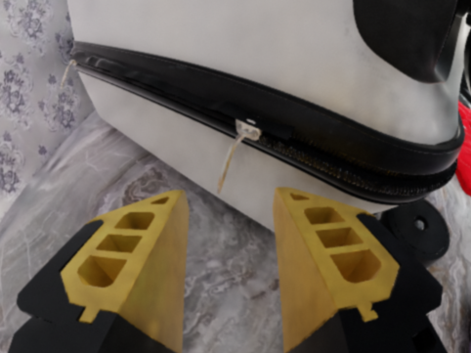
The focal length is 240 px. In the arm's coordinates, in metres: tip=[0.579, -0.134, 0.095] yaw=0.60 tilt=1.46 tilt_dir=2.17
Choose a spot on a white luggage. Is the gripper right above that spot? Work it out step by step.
White luggage: pixel (300, 81)
Spot straight below the gripper: (231, 271)
Error right in the picture: about 0.027 m
Error up in the picture: about 0.016 m
Picture right, in the arm's axes = (cos(yaw), sin(yaw)) = (cos(0.60), sin(0.60)) = (0.825, 0.565)
Picture up, in the arm's axes = (-sin(yaw), cos(yaw)) = (-0.565, 0.825)
Move = error right * picture right + error up * picture up = 0.027 * (0.825, 0.565) + 0.016 * (-0.565, 0.825) = (0.013, 0.028) m
New position = tip + move = (0.579, -0.134) + (0.013, 0.028) = (0.592, -0.106) m
Length of the move = sqrt(0.013^2 + 0.028^2) = 0.031 m
Lined up (within 0.02 m)? 0.031 >= 0.02, so no
